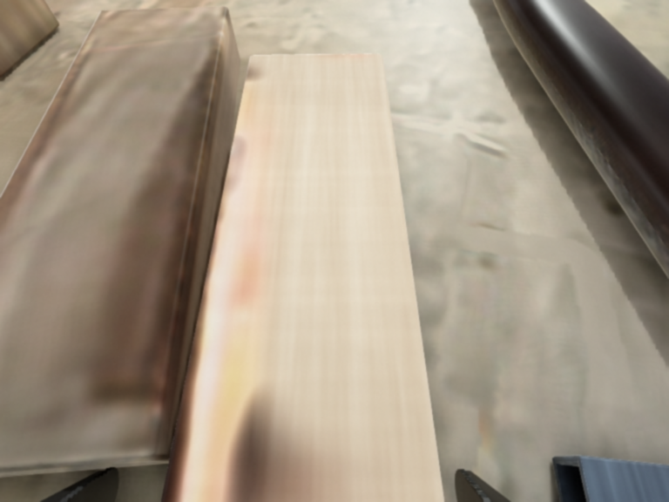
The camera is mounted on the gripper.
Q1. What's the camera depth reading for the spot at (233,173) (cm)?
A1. 9.5 cm

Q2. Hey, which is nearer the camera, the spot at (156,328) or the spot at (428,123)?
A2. the spot at (156,328)

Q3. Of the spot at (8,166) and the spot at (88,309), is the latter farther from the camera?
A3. no

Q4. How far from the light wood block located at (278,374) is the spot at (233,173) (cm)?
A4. 5.4 cm

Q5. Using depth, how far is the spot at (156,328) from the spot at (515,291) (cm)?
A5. 9.4 cm

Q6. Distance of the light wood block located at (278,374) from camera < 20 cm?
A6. yes

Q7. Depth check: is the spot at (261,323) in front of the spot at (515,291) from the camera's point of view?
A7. yes

